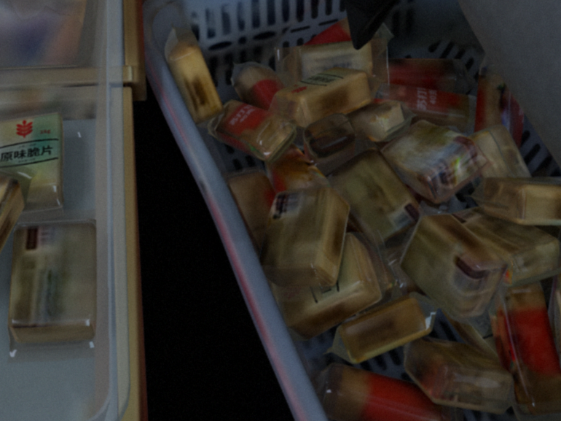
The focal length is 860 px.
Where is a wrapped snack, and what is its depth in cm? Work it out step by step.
Pixel: (319, 216)
Endpoints: (265, 229), (343, 243)
Span in pixels = sqrt((343 - 265)^2 + (243 - 229)^2) = 79 px
Actual span ≈ 5.7 cm
Depth = focal length * actual span / span in pixels = 860 * 5.7 / 79 = 62.1 cm
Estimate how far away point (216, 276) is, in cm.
69.0
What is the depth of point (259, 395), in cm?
63.0
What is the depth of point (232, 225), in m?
0.58
